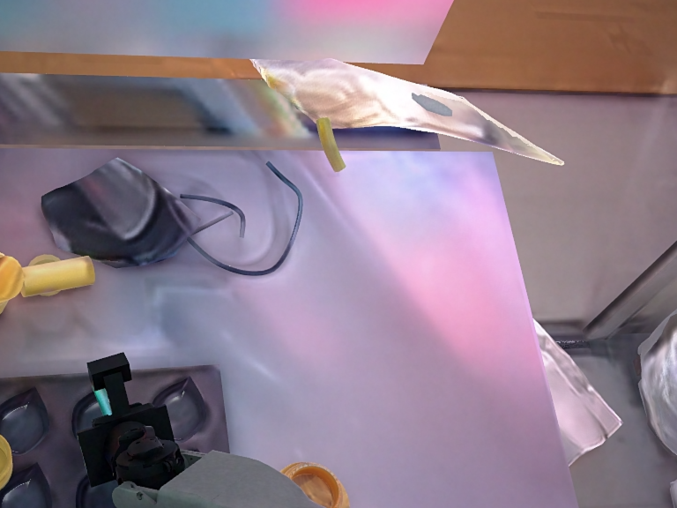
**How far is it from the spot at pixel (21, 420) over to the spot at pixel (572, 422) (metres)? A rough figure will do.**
1.0

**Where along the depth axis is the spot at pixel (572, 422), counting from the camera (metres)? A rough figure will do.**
1.9

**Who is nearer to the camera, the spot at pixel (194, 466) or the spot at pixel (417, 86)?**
spot at pixel (194, 466)

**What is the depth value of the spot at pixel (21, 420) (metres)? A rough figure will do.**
1.3

